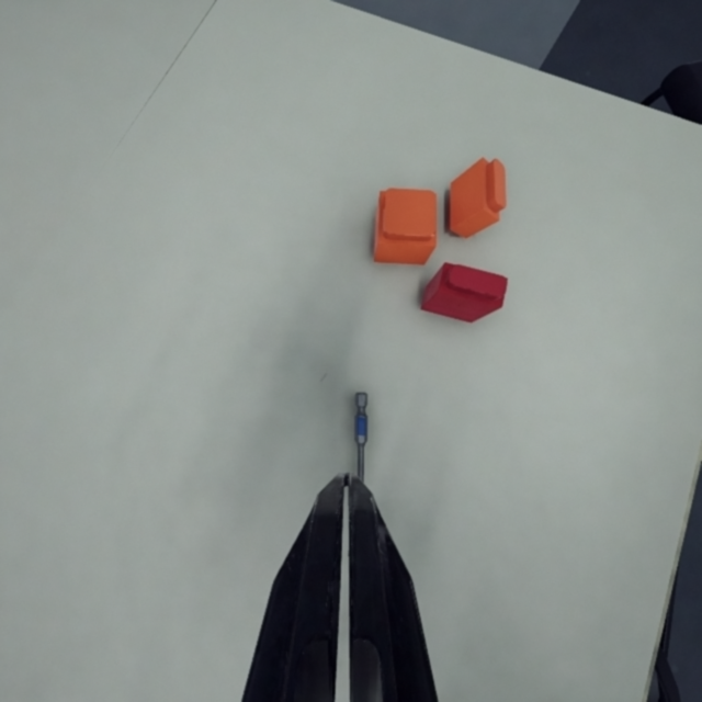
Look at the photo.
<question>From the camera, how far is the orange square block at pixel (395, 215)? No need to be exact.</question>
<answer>0.12 m</answer>
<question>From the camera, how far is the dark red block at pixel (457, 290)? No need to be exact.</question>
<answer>0.11 m</answer>
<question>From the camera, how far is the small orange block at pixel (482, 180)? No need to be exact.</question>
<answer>0.12 m</answer>
